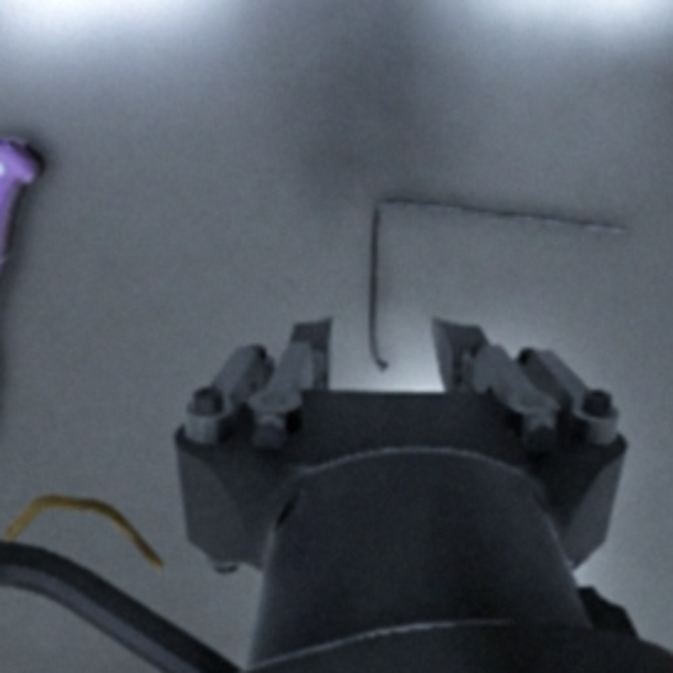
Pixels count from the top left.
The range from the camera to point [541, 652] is 1.7 in.
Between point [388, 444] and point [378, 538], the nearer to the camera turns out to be point [378, 538].
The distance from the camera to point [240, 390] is 5.4 in.
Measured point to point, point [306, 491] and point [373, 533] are 0.9 in apart.
